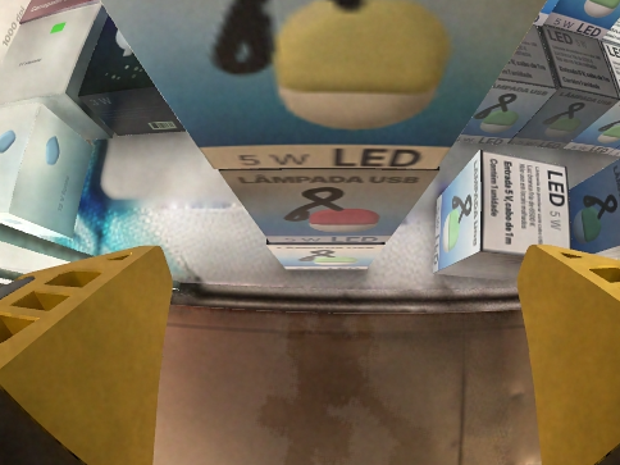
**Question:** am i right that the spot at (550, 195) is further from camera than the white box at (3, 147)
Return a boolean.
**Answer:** false

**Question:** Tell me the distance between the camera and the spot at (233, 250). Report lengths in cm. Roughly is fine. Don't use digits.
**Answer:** twenty-nine centimetres

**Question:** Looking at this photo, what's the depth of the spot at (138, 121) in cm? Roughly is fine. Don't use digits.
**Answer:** twenty-nine centimetres

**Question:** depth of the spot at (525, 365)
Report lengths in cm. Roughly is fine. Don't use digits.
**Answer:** thirty-five centimetres

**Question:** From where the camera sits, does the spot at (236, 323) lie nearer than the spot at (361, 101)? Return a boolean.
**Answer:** false

